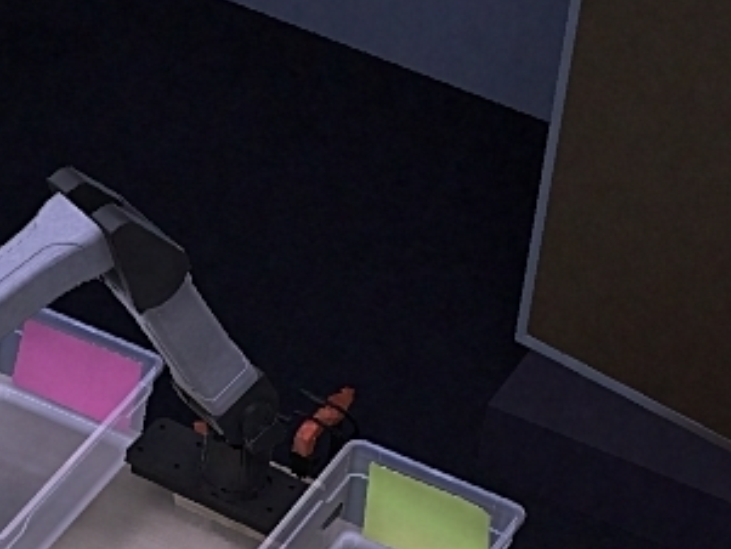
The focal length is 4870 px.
1. Which one is less deep in the scene, the surface at (18, 183) or the surface at (258, 462)?
the surface at (258, 462)
2. Under 400 centimeters from the camera, the surface at (591, 440)? Answer yes or no.
no
3. Report the depth value at the surface at (142, 477).
approximately 450 centimeters
4. Find the depth of the surface at (95, 197).
approximately 415 centimeters
5. Which of the surface at (576, 83) and the surface at (91, 387) is at the greater distance from the camera?
the surface at (576, 83)
6. How far from the surface at (18, 183) is the surface at (142, 477)?
approximately 166 centimeters
